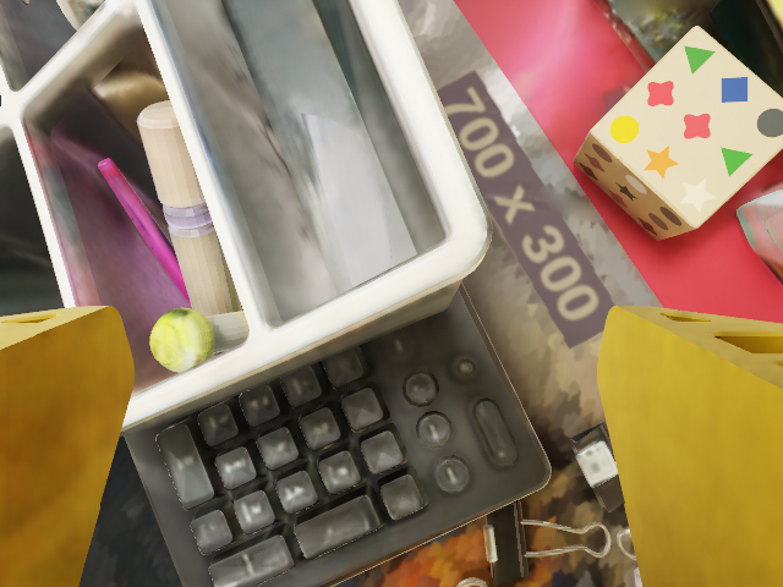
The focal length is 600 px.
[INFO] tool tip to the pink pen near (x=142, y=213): 14.3cm
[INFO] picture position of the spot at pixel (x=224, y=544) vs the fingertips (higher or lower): lower
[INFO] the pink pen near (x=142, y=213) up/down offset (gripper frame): down: 3.0cm
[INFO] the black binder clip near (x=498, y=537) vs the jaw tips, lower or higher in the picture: lower
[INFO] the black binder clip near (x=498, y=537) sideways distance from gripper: right: 5.0cm
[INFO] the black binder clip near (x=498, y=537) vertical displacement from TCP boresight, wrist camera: down: 16.7cm
